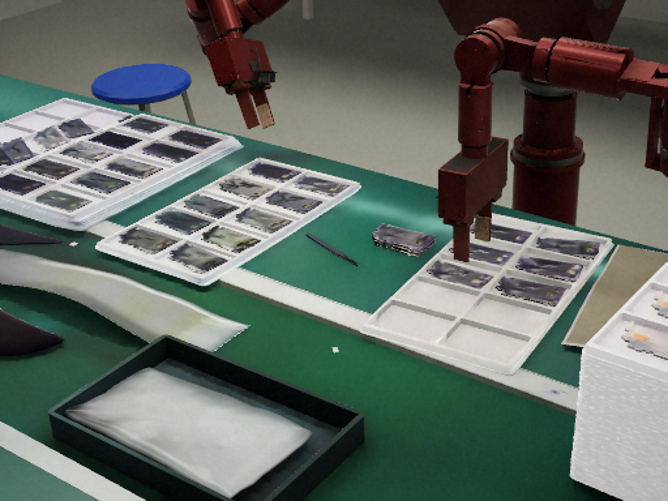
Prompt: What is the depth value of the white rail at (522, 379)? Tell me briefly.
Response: The white rail at (522, 379) sits 1.32 meters from the camera.

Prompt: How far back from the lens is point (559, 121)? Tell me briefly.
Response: From where the picture was taken, point (559, 121) is about 1.98 meters away.

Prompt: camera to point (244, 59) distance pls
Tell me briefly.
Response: Point (244, 59) is at a depth of 1.80 meters.

